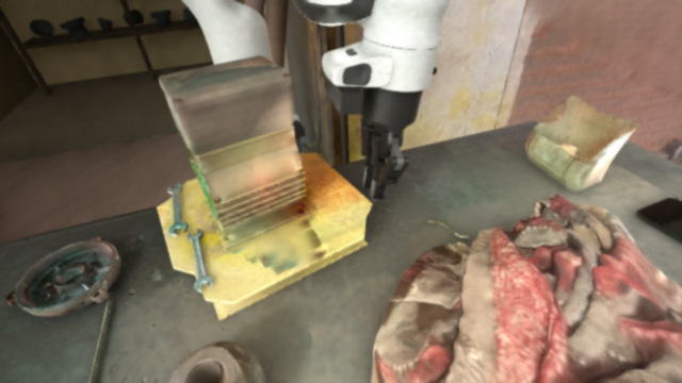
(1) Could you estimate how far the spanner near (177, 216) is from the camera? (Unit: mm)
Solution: 458 mm
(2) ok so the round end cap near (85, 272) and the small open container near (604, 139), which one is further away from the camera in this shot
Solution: The small open container
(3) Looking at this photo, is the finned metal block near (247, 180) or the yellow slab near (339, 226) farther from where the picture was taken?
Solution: The yellow slab
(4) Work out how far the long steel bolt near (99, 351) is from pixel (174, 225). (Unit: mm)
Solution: 158 mm
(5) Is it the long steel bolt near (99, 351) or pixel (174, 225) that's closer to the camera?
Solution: The long steel bolt near (99, 351)
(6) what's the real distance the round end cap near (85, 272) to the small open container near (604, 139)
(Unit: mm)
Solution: 775 mm
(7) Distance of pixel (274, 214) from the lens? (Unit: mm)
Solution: 447 mm
